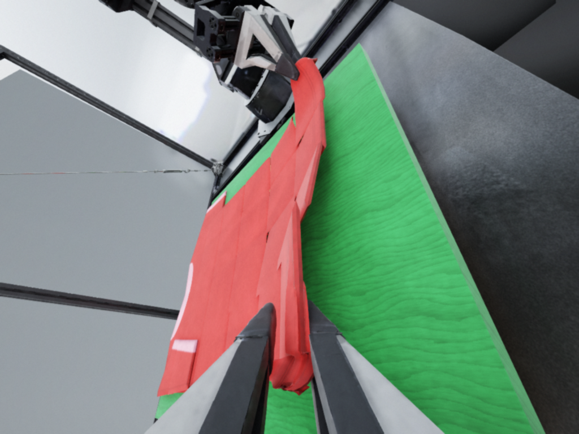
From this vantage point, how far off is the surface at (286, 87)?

56 centimetres

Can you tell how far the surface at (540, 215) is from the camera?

16 centimetres

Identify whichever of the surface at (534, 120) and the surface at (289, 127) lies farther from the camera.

The surface at (289, 127)

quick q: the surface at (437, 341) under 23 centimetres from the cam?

Yes

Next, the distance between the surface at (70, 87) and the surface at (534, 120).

103 centimetres

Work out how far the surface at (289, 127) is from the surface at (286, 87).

29 centimetres

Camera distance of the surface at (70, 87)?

67 centimetres

